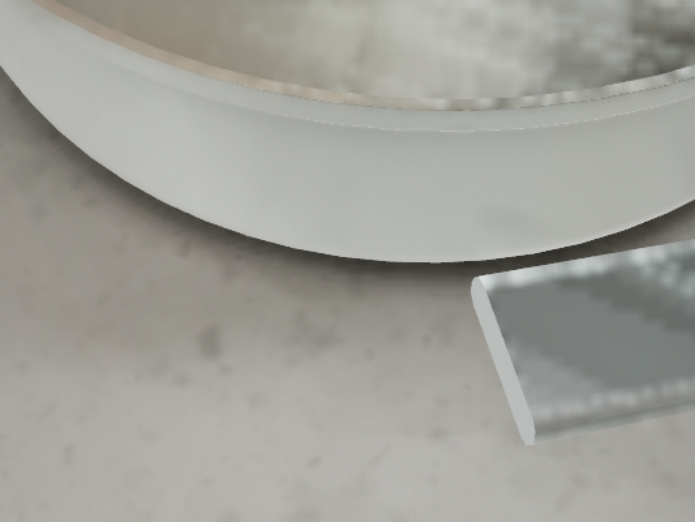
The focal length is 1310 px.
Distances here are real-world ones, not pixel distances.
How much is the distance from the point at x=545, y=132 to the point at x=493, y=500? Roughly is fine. 7 centimeters
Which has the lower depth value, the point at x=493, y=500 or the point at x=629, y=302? The point at x=629, y=302
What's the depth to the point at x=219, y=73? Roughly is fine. 19 centimeters
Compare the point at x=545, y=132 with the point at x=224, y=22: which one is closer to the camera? The point at x=545, y=132
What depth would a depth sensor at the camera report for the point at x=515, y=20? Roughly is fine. 27 centimeters
